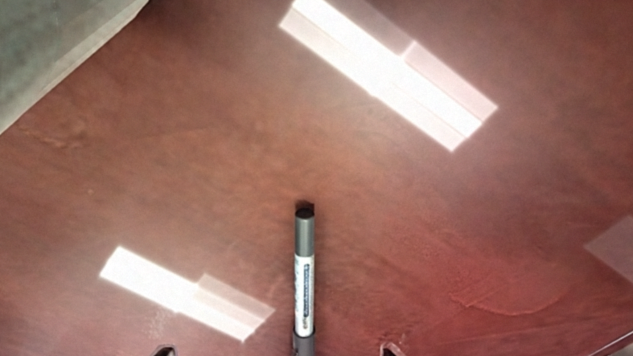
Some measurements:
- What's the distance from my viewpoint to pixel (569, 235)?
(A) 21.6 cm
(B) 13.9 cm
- A
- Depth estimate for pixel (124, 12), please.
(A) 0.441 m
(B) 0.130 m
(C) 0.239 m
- B
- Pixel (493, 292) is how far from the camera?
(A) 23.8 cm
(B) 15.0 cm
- A
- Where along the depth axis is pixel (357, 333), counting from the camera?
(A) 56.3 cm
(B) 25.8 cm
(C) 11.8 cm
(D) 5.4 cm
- B
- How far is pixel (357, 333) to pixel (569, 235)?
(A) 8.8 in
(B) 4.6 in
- B
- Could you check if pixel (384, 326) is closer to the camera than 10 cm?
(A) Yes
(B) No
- B
